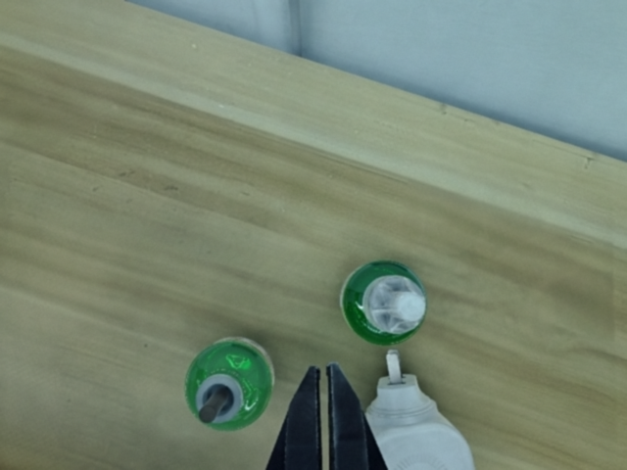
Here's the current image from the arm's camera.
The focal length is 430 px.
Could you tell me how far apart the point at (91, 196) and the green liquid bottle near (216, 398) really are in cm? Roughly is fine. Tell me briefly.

It comes to 15 centimetres.

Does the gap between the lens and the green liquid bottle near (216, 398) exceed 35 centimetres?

no

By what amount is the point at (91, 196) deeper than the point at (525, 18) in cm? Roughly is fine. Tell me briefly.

Estimated 6 centimetres.

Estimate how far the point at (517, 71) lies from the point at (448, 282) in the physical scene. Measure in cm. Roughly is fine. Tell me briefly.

I'd say 13 centimetres.

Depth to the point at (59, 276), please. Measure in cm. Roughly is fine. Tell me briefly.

Roughly 25 centimetres from the viewpoint.

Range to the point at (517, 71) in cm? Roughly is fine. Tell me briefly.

I'd say 24 centimetres.

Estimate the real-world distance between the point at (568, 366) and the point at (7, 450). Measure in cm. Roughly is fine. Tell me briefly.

Around 33 centimetres, point to point.

